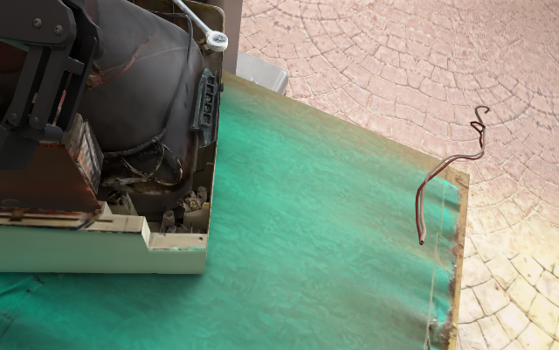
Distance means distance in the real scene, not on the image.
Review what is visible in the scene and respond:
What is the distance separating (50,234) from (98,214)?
50 mm

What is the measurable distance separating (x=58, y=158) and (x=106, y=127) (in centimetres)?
11.7

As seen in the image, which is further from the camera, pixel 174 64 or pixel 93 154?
pixel 174 64

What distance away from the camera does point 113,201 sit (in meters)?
0.402

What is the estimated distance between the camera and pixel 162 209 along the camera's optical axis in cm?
49.5

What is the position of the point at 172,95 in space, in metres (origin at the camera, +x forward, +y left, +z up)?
(0.454, 0.143, 0.105)

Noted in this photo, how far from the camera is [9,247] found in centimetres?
36.9

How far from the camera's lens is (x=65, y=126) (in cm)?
16.4

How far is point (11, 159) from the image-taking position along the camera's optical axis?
0.159 metres

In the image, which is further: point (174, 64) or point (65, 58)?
point (174, 64)

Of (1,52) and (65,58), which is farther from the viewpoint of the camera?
(1,52)

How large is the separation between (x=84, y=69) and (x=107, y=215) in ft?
0.708

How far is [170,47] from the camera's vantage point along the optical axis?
488 millimetres

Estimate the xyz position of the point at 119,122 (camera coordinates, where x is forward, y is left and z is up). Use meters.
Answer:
(0.402, 0.189, 0.061)

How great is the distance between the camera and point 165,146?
41.9 cm

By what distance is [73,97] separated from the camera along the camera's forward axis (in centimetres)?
16.3

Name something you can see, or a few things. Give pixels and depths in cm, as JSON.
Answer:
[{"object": "white wrench", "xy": [214, 38], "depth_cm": 56.3}, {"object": "dark bracket", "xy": [204, 122], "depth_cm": 48.2}]

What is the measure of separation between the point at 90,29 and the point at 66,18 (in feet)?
0.065
